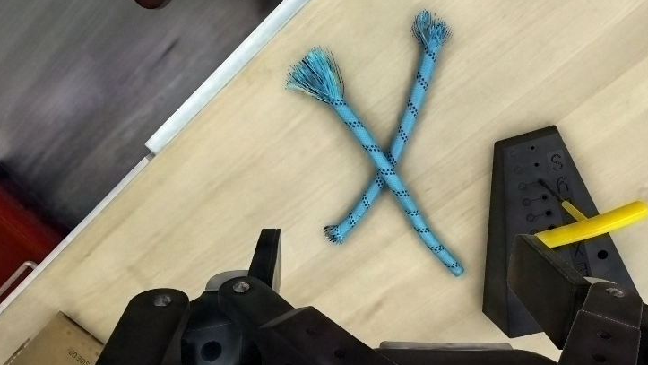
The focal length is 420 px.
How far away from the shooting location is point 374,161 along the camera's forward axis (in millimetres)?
397

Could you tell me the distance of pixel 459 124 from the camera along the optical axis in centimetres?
40.3

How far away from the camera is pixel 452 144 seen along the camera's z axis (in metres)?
0.411

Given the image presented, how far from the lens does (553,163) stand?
0.390 m

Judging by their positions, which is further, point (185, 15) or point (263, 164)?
point (185, 15)

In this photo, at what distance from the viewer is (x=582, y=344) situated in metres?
0.086

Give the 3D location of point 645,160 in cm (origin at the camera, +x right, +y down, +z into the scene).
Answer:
(30.8, -2.1, 40.3)

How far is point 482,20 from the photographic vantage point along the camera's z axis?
369 millimetres

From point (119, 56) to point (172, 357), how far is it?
1.362 meters

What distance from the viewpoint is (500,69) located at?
0.383m

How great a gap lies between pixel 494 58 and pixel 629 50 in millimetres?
115

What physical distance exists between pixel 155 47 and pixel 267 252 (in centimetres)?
127.4

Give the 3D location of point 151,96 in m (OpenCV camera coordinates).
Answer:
(-0.528, -0.264, 1.292)

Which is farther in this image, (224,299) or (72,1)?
(72,1)

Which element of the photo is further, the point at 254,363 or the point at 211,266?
the point at 211,266

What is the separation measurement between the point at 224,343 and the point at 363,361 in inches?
1.70

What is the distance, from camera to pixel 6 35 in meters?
1.256
